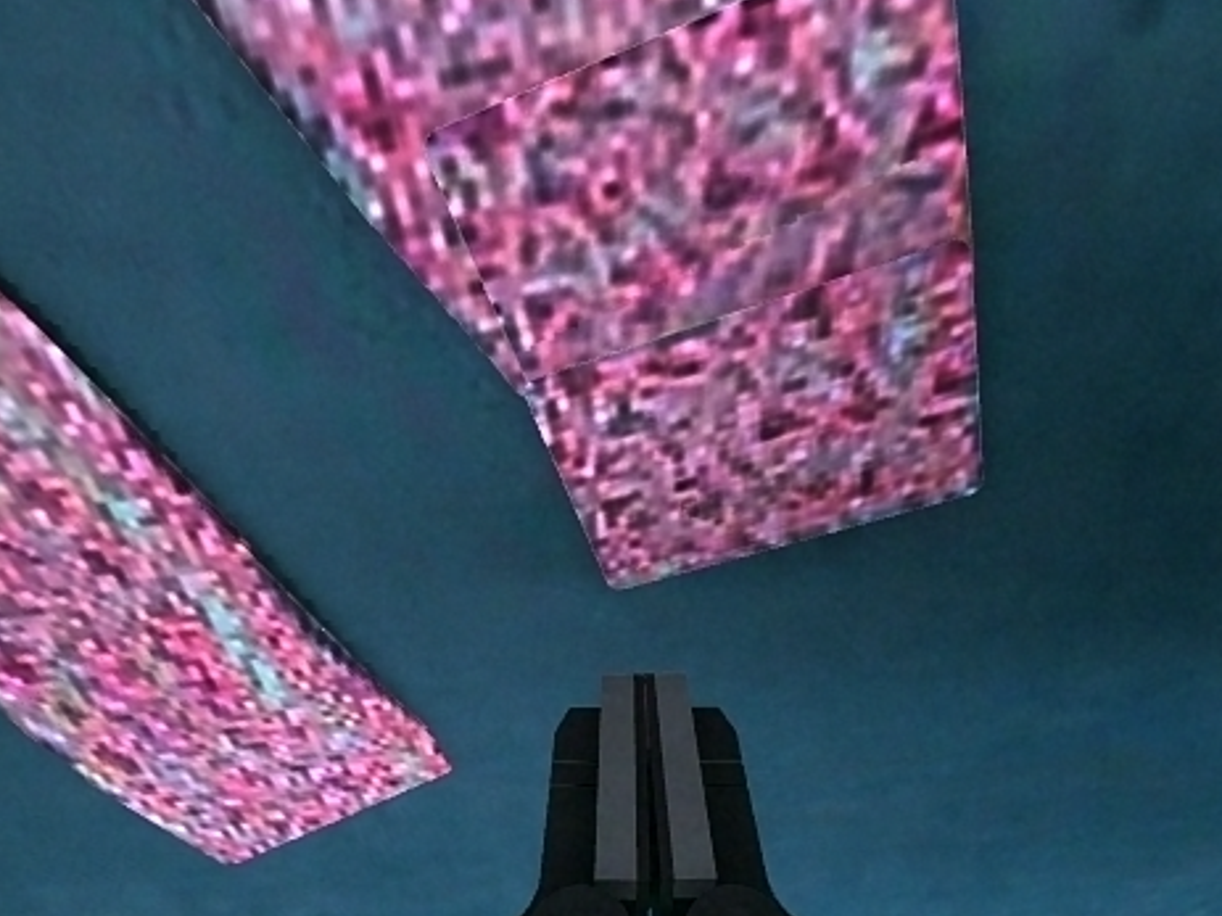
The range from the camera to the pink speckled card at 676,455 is six inches.
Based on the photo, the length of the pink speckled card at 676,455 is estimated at three inches.
